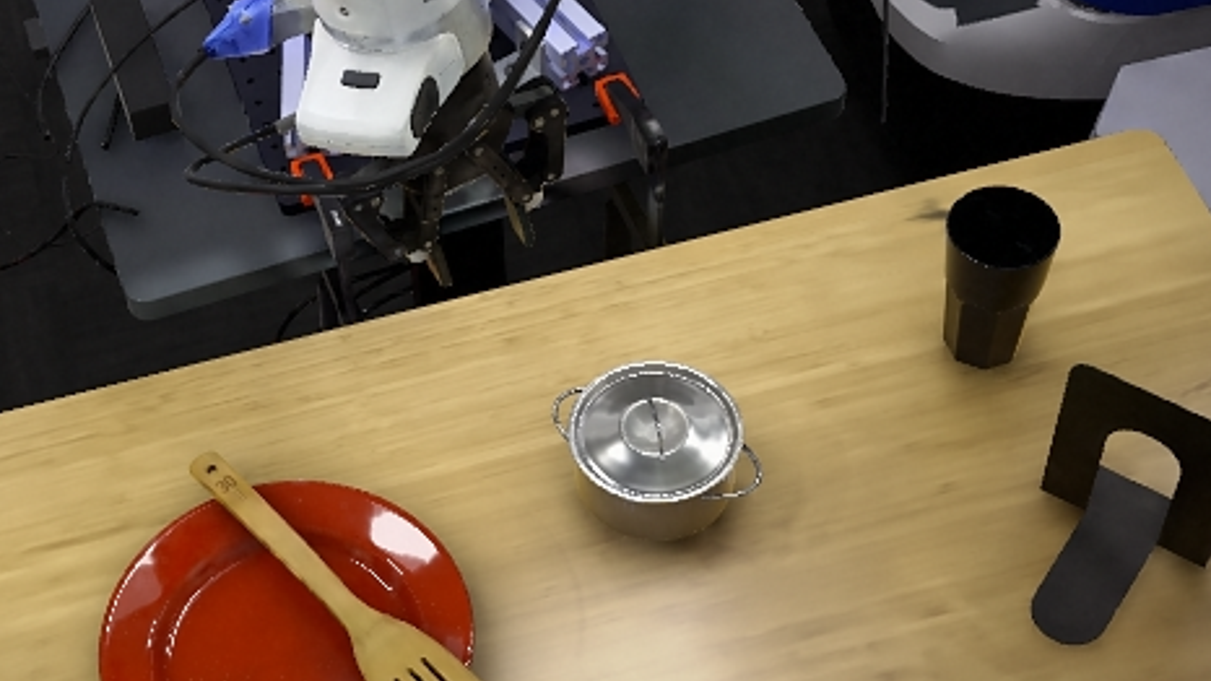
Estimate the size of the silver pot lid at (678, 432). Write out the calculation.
Real size ≈ 12.1 cm
Edges: (566, 432), (742, 432)
Size in the image = 742 − 566 = 176 px
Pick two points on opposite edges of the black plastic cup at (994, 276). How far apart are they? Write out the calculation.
Real size ≈ 7.0 cm
Edges: (943, 274), (1047, 279)
Size in the image = √((1047 − 943)² + (279 − 274)²) = 104 px
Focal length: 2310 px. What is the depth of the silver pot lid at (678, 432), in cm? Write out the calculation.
Depth = focal length × real size ÷ size in the image = 2310 × 12.1 ÷ 176 = 158.8 cm
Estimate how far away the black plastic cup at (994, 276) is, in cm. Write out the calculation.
Depth = focal length × real size ÷ size in the image = 2310 × 7.0 ÷ 104 = 155.5 cm
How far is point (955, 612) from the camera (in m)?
1.557
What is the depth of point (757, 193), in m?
2.715
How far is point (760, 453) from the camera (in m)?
1.653
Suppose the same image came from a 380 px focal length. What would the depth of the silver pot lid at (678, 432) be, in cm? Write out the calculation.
Depth = focal length × real size ÷ size in the image = 380 × 12.1 ÷ 176 = 26.1 cm
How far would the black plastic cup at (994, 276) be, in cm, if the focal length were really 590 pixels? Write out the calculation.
Depth = focal length × real size ÷ size in the image = 590 × 7.0 ÷ 104 = 39.7 cm
